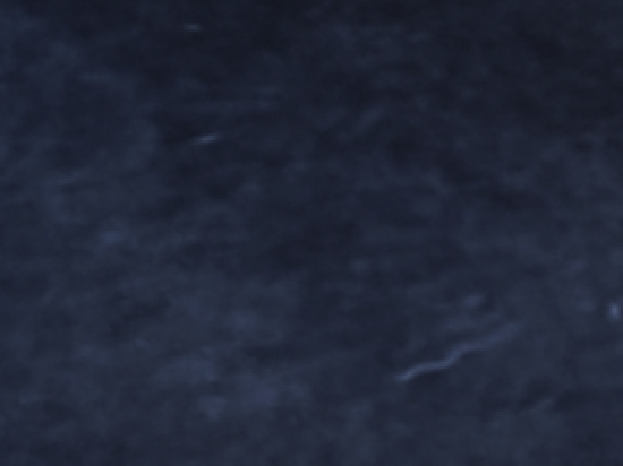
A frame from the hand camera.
Q: So how far away from us is pixel [352, 123] in this picture (centimetres)?
A: 23.5 centimetres
Q: does pixel [429, 100] sit further than 10 centimetres away from the lens
A: yes
Q: So how far away from us is pixel [1, 179] in this picture (centimetres)?
A: 24.4 centimetres
Q: In this image, is pixel [168, 252] over 40 centimetres away from the camera?
A: no
Q: How far does the camera sit from pixel [497, 376] (centimetres)?
A: 21.9 centimetres
Q: depth from camera for pixel [422, 247]
Answer in centimetres.
A: 22.7 centimetres
